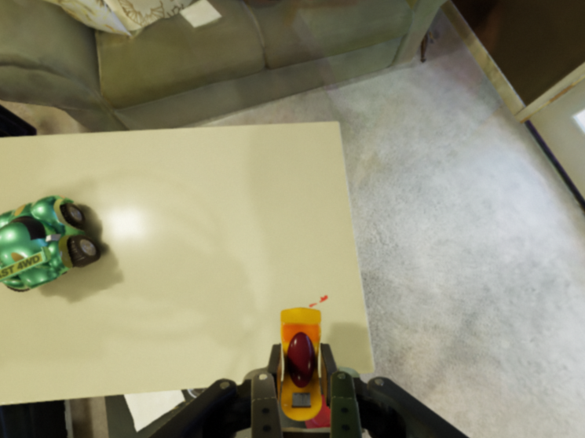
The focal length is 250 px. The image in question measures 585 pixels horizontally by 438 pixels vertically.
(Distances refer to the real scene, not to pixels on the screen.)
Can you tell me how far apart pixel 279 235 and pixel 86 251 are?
17.3 cm

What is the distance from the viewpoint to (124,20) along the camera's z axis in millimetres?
1219

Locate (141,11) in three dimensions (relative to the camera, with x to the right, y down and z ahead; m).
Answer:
(-0.724, -1.001, 1.224)

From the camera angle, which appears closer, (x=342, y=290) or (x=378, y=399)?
(x=378, y=399)

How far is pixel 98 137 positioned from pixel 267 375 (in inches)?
11.81

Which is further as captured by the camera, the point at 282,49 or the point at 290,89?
the point at 290,89

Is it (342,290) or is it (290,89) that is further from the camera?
(290,89)

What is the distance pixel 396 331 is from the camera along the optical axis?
4.183ft

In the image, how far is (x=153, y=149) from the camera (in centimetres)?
27.6

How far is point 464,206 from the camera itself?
4.775 feet

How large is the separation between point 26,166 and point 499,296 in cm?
179.5

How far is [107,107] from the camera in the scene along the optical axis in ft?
4.174

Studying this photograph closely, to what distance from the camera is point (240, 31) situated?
1.256 meters

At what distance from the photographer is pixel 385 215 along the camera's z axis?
143.9 cm

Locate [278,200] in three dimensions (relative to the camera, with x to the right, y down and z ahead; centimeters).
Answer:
(-1.4, -1.9, 26.2)

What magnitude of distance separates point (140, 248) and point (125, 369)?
0.105m

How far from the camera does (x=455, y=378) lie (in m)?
1.219
